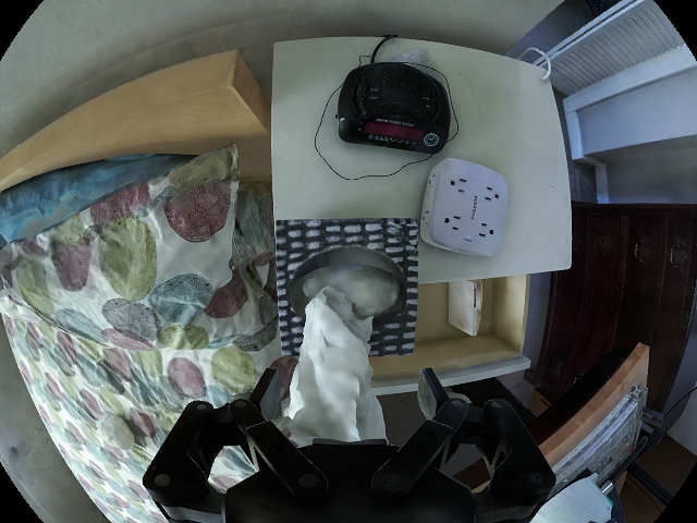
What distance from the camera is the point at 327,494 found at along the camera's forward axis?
0.215 ft

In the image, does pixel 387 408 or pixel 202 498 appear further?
pixel 387 408

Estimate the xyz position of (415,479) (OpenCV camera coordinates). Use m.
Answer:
(0.021, 0.069, 0.067)

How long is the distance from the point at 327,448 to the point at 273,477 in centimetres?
2.5

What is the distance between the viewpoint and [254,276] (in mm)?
575

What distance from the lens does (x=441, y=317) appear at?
544mm

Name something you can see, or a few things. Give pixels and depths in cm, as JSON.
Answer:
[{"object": "white paper towel", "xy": [331, 333], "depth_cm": 18.0}, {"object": "patterned pillow", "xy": [80, 267], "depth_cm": 31.3}, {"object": "white power strip", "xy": [469, 215], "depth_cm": 30.0}]

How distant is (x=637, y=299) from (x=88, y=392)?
191.2cm

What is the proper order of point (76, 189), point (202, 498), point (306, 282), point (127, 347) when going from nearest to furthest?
point (202, 498), point (306, 282), point (76, 189), point (127, 347)

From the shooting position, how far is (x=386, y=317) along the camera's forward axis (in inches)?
9.05

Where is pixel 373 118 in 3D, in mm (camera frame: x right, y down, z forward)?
(27, -160, 280)

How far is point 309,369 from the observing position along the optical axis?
0.621 ft

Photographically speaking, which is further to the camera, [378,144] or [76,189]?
[76,189]

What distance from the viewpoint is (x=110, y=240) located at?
32.9 centimetres

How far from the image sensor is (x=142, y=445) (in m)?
0.662

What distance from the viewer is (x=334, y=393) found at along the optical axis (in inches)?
6.25

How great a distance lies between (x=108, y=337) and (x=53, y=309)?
14.0 centimetres

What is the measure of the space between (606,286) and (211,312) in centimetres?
119.8
